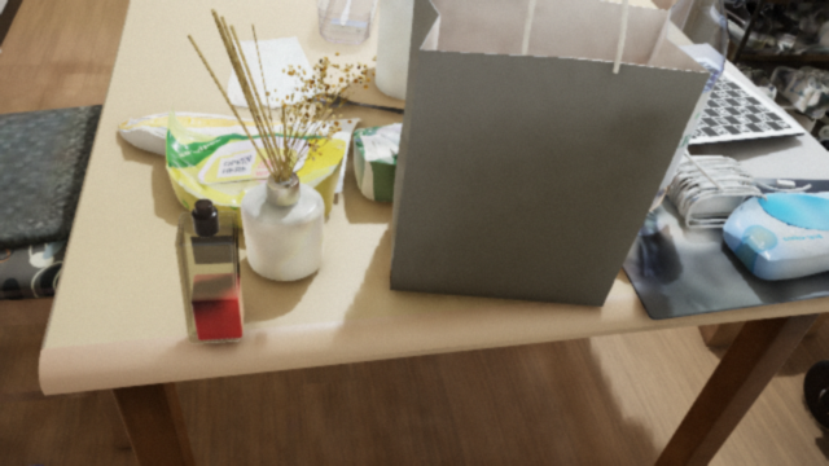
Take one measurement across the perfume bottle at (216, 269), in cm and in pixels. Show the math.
Real span ≈ 4.6 cm
Edge pixels: (178, 272), (239, 268)
Apparent span = √((239 - 178)² + (272 - 268)²) = 61 px
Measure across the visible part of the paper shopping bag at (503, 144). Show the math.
Real span ≈ 23.9 cm
Edge pixels: (400, 136), (672, 158)
Apparent span = √((672 - 400)² + (158 - 136)²) = 273 px
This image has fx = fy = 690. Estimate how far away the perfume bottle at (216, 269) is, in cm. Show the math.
Depth = focal length · real span / apparent span = 690 · 4.6 / 61 = 52.0 cm
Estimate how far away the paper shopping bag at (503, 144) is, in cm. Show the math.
Depth = focal length · real span / apparent span = 690 · 23.9 / 273 = 60.4 cm
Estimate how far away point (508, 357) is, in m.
1.578
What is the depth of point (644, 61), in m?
0.601
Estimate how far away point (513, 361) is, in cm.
157.1
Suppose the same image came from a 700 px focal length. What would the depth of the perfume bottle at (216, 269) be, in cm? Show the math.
Depth = focal length · real span / apparent span = 700 · 4.6 / 61 = 52.8 cm
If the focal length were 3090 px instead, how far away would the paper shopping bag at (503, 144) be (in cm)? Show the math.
Depth = focal length · real span / apparent span = 3090 · 23.9 / 273 = 270.5 cm
